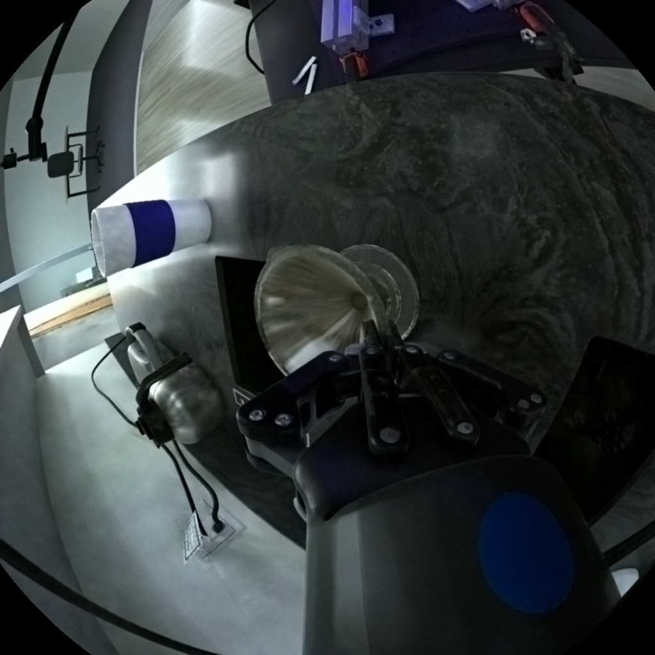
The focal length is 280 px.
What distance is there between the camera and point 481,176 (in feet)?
0.509

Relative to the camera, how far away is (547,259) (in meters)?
0.148

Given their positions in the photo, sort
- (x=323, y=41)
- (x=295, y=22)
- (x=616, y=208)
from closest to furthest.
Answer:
1. (x=616, y=208)
2. (x=323, y=41)
3. (x=295, y=22)

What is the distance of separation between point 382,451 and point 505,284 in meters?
0.167

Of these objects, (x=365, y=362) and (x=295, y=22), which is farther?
(x=295, y=22)

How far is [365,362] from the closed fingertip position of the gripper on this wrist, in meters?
0.059

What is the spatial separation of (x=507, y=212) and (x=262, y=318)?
7.82 inches

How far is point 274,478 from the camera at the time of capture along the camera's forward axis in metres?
0.497

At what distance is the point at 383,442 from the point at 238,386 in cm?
43.6

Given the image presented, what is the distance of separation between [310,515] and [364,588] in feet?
0.107

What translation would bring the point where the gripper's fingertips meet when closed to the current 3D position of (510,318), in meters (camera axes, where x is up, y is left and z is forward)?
(0.010, -0.108, 0.002)

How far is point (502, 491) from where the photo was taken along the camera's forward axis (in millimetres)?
37

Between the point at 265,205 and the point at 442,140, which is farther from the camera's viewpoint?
the point at 265,205

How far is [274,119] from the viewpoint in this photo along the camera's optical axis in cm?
23.1

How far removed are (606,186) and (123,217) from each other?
0.445 m

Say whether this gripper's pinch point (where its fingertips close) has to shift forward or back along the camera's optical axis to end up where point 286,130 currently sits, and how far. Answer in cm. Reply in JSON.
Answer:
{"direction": "forward", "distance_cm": 5.2}

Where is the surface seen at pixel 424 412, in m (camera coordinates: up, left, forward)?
(-0.031, -0.035, 0.094)

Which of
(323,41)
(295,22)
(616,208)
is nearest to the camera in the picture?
(616,208)

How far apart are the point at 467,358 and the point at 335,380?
6.4 centimetres

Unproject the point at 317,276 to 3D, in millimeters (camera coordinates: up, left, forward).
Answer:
(37, 7, 202)

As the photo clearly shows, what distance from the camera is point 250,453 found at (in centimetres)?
9.6

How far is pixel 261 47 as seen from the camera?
31.3 centimetres

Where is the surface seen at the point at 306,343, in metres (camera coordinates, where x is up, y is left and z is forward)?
(-0.013, 0.017, 0.224)

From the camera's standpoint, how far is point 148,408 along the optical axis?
436 millimetres

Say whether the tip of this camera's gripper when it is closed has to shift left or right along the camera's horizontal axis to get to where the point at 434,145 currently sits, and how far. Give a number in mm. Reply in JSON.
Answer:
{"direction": "right", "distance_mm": 48}

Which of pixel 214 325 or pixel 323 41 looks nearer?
pixel 323 41

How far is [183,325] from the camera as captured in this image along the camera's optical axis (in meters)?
0.529
